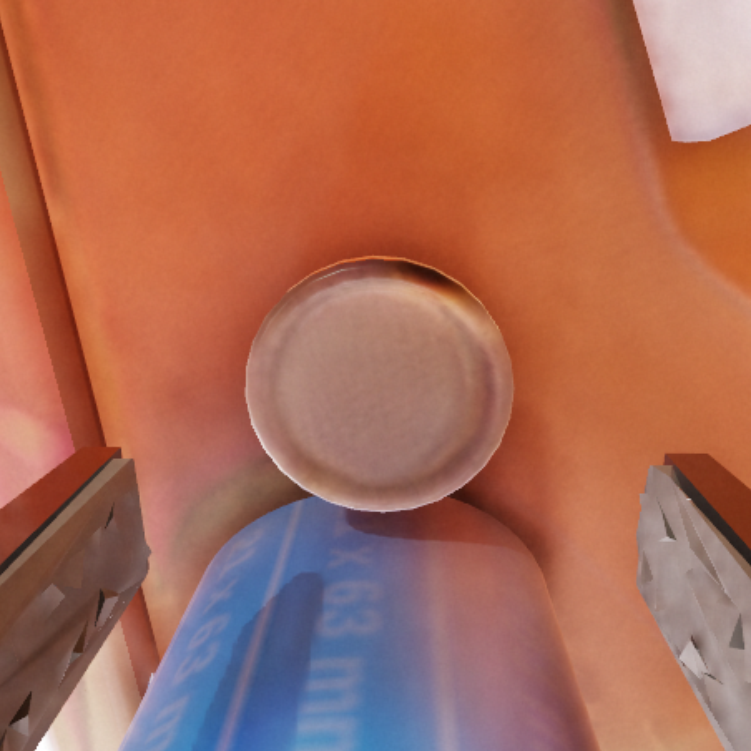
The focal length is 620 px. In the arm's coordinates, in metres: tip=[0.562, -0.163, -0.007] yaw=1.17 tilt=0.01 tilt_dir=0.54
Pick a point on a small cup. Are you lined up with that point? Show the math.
Small cup: at (399, 368)
Where the gripper would land: (391, 418)
Gap right in the image ≈ 0.002 m
Gap up in the image ≈ 0.008 m
Image right, in the arm's axes = (cos(yaw), sin(yaw)) = (cos(1.17), sin(1.17)) = (0.390, 0.921)
Image up, in the arm's axes = (-sin(yaw), cos(yaw)) = (-0.921, 0.390)
Move = gap right × image right + gap up × image up = 0.002 × (0.390, 0.921) + 0.008 × (-0.921, 0.390) = (-0.007, 0.005) m
Target = tip + move = (0.562, -0.163) + (-0.007, 0.005) = (0.555, -0.158) m
Length of the move = √((-0.007)² + 0.005²) = 0.009 m
Lined up (within 0.02 m)? 0.009 < 0.02, so yes
